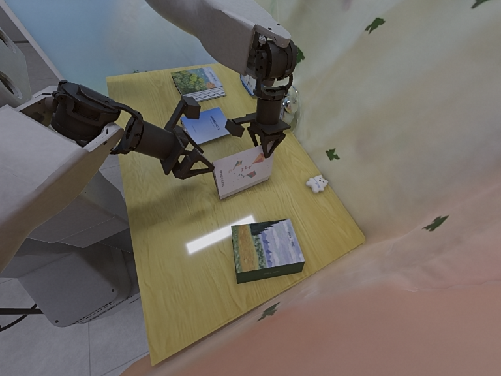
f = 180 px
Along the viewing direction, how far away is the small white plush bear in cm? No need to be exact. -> 59
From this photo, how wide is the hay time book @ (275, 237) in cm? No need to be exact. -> 18
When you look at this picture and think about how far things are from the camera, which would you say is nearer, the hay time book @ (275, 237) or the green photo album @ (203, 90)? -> hay time book
